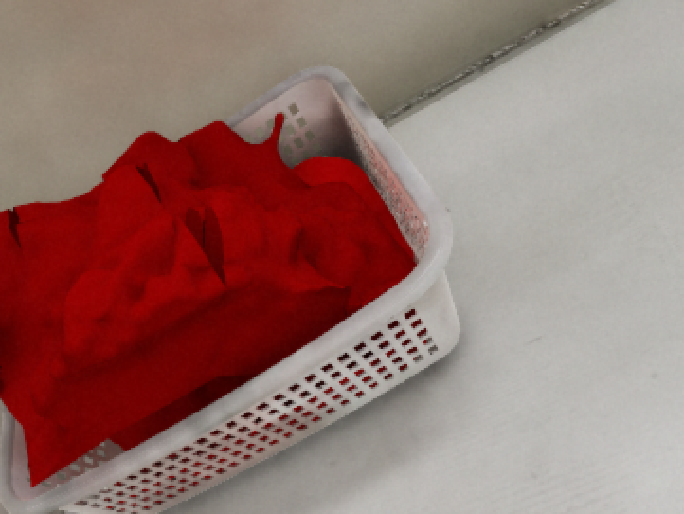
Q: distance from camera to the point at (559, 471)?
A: Looks like 35.4 centimetres.
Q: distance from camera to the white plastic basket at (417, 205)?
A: Looks like 37.0 centimetres.
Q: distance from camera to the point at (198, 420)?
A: Looks like 35.0 centimetres.
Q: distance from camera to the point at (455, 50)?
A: Looks like 61.4 centimetres.
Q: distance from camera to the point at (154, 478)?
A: Looks like 40.4 centimetres.
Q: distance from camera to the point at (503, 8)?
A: Looks like 59.0 centimetres.
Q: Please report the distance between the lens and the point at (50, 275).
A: Depth: 39.1 centimetres.
